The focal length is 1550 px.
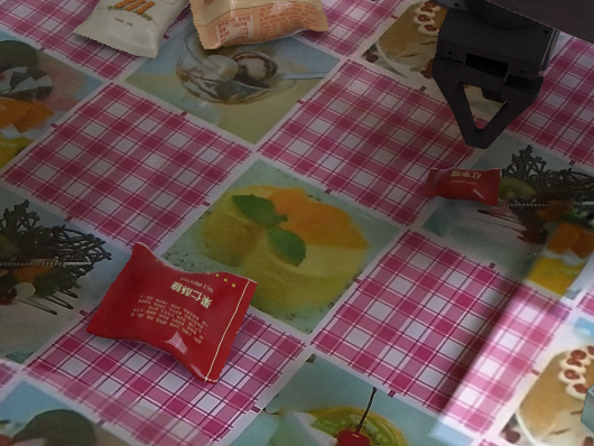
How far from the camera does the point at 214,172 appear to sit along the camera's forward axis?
42.45 inches

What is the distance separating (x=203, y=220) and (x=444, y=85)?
191 mm

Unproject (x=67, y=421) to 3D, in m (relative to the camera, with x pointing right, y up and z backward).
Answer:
(-0.134, -0.117, -0.909)

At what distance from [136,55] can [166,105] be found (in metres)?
0.056

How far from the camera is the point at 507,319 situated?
3.281ft

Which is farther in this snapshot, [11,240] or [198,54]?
[198,54]

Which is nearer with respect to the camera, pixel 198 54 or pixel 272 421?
pixel 272 421

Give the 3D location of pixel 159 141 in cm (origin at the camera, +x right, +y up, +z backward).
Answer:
(-9.7, 5.7, -109.7)

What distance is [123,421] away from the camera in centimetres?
91.4

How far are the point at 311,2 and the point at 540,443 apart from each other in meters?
0.404

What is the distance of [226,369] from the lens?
0.956 m

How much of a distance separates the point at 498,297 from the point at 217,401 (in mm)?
204

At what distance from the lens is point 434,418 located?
941 millimetres

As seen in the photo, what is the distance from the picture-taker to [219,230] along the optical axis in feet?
3.412

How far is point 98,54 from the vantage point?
3.807ft

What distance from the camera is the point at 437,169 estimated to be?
3.570 ft

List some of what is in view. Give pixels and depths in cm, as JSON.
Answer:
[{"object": "cream snack cake pack", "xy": [257, 8], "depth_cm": 115.7}, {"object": "small red candy pack", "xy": [464, 189], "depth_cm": 106.1}, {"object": "red snack pack", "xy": [196, 326], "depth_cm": 95.0}, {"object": "white snack pack", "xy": [140, 1], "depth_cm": 117.7}]

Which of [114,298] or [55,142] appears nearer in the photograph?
[114,298]
